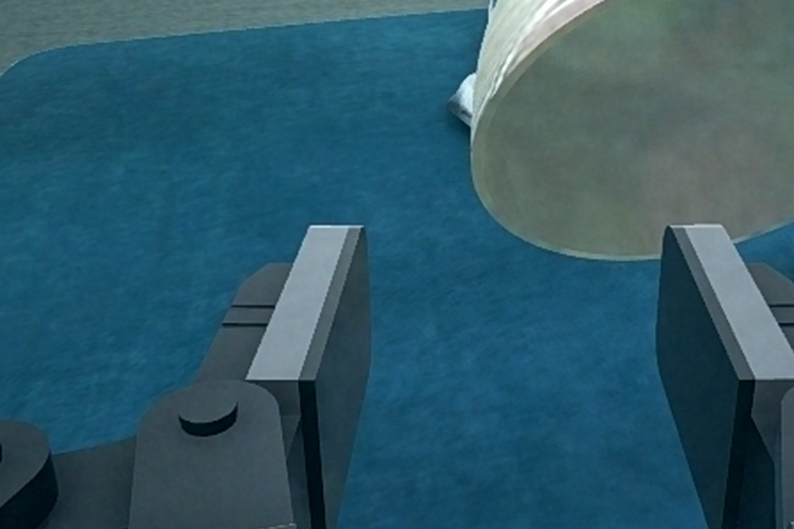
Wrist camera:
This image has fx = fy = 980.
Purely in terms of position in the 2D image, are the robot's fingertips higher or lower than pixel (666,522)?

Higher.

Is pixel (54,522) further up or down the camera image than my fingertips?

Down.

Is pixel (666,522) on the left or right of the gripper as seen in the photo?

Right.

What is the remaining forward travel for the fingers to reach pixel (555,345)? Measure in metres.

About 0.290 metres.

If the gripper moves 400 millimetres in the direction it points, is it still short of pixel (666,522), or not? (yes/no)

No.

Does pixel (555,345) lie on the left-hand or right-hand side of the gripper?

Right.

